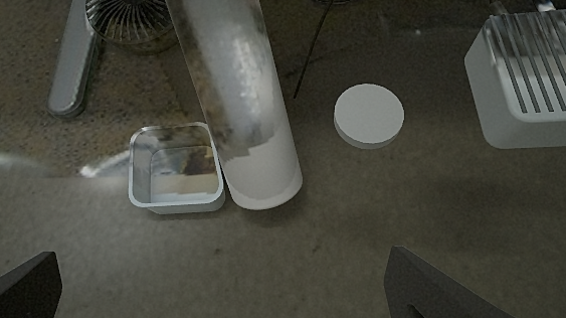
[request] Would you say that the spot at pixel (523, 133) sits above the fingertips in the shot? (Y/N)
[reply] Y.
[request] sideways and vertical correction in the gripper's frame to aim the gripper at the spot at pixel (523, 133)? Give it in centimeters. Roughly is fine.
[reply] Go 21 cm to the right and 5 cm down.
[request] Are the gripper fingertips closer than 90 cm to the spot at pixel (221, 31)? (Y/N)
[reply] Y
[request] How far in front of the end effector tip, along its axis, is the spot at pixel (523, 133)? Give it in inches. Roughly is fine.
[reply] Roughly 7 in.
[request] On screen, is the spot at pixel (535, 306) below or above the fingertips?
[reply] The spot at pixel (535, 306) appears below the fingertips in the picture.
